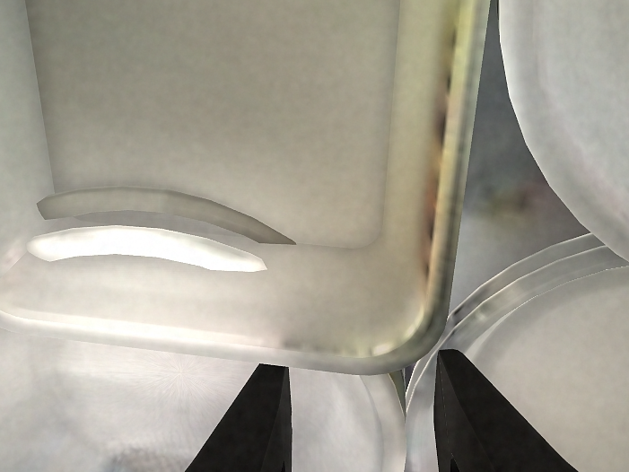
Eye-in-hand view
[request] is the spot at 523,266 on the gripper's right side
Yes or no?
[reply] yes
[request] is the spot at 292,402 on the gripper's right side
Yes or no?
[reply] no
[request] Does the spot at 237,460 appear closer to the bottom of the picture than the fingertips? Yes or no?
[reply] Yes.
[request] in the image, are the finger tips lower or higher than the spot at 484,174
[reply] In the image, the finger tips appear lower than the spot at 484,174.
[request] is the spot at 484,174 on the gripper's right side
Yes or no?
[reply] yes
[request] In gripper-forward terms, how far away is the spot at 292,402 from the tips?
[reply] It's 0.01 m.
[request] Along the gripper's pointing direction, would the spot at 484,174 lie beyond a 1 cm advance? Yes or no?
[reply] yes
